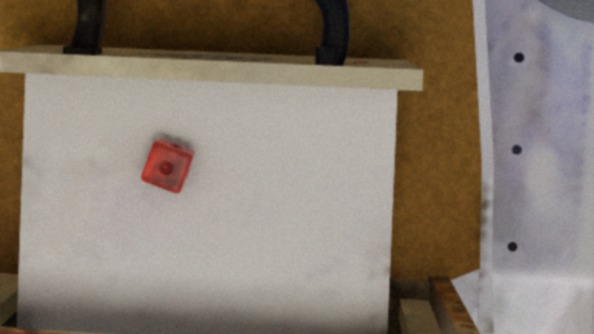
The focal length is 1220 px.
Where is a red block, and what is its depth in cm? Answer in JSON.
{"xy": [176, 162], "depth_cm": 95.7}
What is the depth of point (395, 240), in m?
1.089
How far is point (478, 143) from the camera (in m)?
1.080
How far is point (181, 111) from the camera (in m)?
0.989
